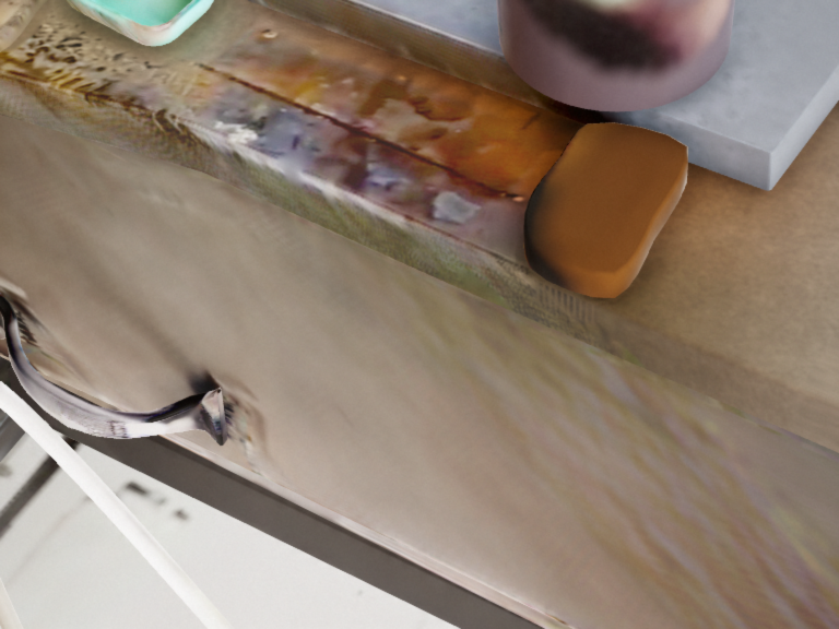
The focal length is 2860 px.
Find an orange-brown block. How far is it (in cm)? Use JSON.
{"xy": [597, 223], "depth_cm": 87.8}
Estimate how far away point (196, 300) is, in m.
1.008
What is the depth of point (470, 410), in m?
0.959
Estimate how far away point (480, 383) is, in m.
0.946
